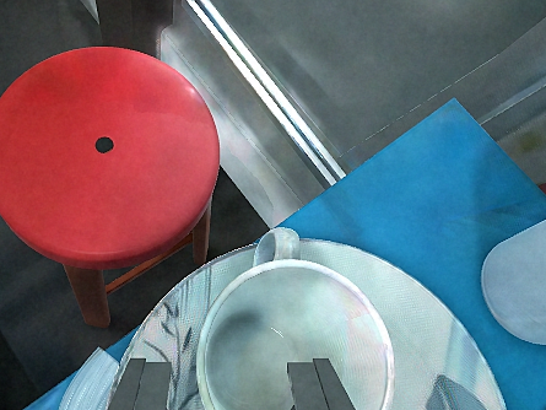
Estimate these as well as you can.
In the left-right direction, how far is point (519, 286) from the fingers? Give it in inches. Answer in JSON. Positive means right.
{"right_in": 6.9}
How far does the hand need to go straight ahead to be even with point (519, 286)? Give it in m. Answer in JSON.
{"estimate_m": 0.148}
